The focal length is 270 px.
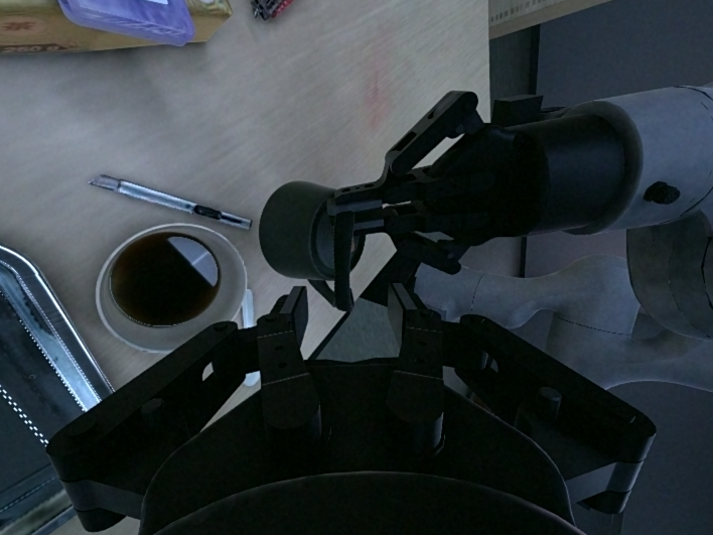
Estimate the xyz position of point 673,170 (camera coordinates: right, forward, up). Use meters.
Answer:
(0.173, 0.158, 0.053)

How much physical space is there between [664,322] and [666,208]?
101 mm

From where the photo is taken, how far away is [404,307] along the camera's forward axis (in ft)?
0.40

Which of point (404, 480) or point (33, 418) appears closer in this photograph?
point (404, 480)

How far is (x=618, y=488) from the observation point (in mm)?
64

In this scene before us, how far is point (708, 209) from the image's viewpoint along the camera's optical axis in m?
0.18

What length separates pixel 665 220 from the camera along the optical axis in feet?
0.61

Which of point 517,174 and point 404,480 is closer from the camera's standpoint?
point 404,480

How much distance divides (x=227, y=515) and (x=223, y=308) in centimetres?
30.1

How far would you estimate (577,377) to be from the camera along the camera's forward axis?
0.08 meters

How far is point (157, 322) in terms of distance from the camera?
262 mm

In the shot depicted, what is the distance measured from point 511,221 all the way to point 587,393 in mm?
150

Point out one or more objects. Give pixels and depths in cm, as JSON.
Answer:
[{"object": "silver utility knife", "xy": [241, 221], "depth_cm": 32.5}, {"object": "white bowl", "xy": [153, 283], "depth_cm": 25.4}]

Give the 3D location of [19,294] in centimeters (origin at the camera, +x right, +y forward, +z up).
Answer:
(-25.7, 19.8, -2.1)

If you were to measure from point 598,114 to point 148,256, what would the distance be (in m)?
0.36

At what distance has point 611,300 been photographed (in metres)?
0.47

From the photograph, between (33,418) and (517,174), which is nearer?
(517,174)

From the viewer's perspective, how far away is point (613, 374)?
0.47 meters
